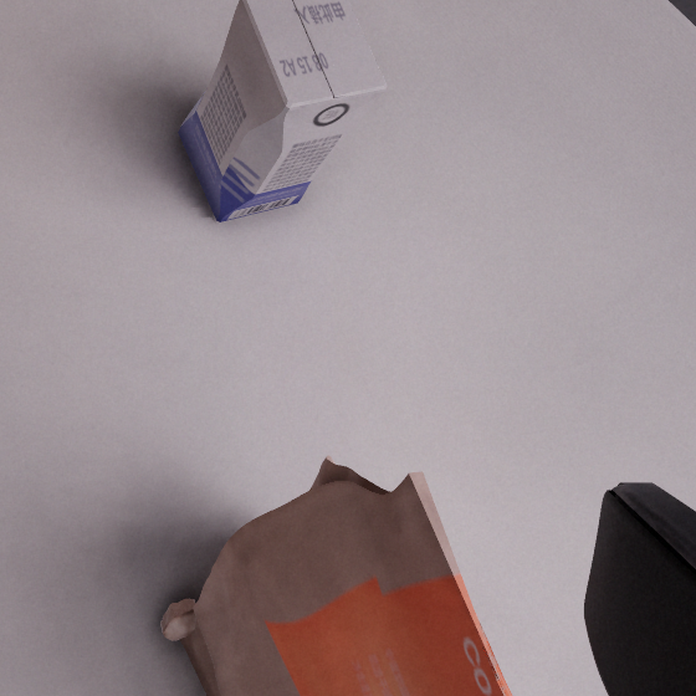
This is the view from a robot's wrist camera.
How much farther away does the point at [496, 467] sit than the brown package at pixel [378, 655], in centimetres? Return JSON. Answer: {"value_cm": 17.7}
Would you say the point at [153, 523] is behind the point at [472, 155], depth-wise, from the camera's view? Return JSON. Answer: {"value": false}
Depth order question: does the point at [592, 136] come after the point at [252, 218] going away from the camera? Return JSON. Answer: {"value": true}
